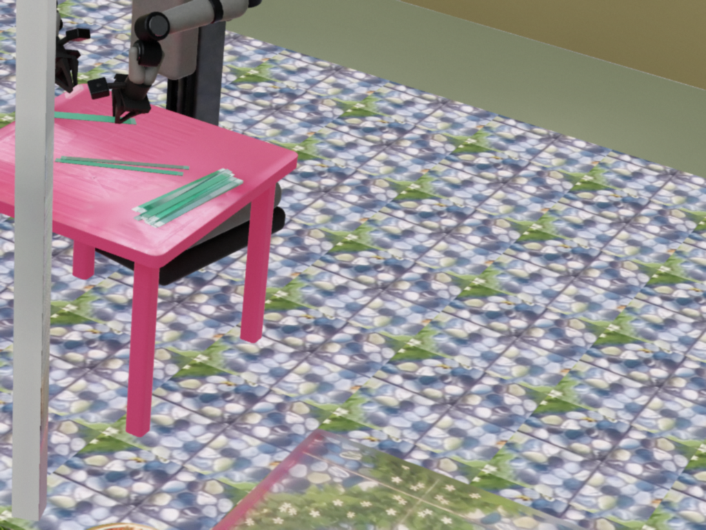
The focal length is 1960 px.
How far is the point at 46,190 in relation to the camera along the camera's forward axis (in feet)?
12.469

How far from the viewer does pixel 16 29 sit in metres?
3.637

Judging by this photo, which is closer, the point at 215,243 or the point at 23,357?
the point at 23,357

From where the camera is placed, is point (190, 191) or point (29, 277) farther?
point (190, 191)

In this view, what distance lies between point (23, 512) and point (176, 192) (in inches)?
31.77

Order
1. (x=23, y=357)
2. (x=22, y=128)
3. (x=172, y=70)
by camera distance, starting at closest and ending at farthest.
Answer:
(x=22, y=128) < (x=23, y=357) < (x=172, y=70)

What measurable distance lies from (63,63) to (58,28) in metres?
0.113

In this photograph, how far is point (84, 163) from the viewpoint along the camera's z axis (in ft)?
14.880

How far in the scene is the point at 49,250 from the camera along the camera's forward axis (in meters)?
3.897

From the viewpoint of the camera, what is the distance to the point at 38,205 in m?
3.808

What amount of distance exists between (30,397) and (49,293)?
0.231 metres

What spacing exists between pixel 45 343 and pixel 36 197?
345 mm

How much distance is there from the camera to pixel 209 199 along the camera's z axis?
4435mm

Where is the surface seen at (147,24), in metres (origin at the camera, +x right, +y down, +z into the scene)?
(-0.454, -0.532, 4.331)

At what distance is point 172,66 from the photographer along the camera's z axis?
16.205ft

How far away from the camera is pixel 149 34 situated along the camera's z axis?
4.333 meters

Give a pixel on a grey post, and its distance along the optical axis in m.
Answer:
[31,345], 3.965 m

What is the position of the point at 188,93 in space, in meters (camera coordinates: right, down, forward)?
(-0.429, -0.447, 5.098)

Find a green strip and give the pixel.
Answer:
(112, 119)
